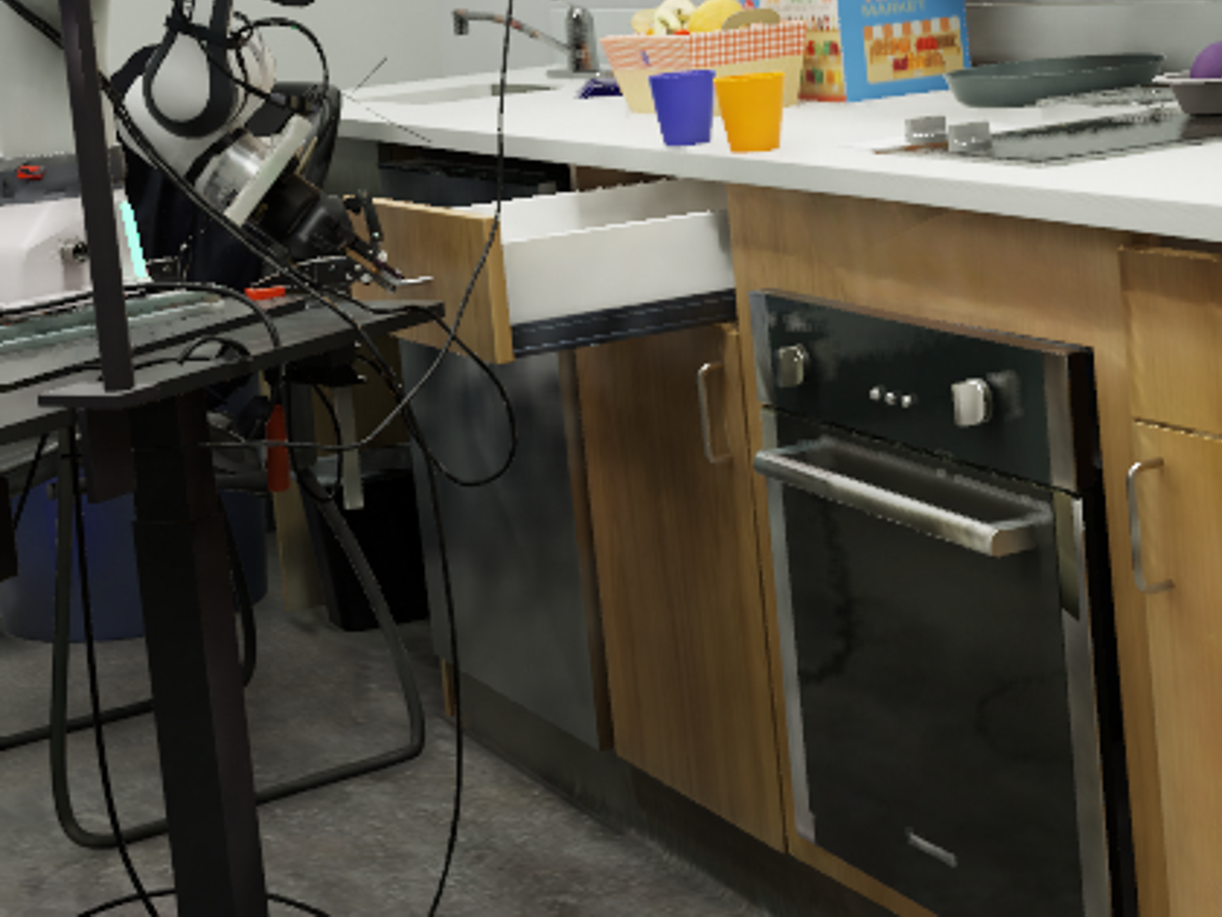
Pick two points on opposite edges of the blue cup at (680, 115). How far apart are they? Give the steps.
Actual size ≈ 8.3 cm
Edge pixels: (680, 70), (680, 145)
Apparent size = 145 − 70 = 75 px
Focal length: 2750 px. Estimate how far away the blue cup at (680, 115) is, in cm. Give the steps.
Distance = focal length × actual size ÷ apparent size = 2750 × 8.3 ÷ 75 = 304.3 cm
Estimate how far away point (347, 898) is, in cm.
325.6
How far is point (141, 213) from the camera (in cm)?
372.8
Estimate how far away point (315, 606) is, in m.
4.681
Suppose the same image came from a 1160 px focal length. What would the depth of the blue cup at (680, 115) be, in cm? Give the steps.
Distance = focal length × actual size ÷ apparent size = 1160 × 8.3 ÷ 75 = 128.4 cm
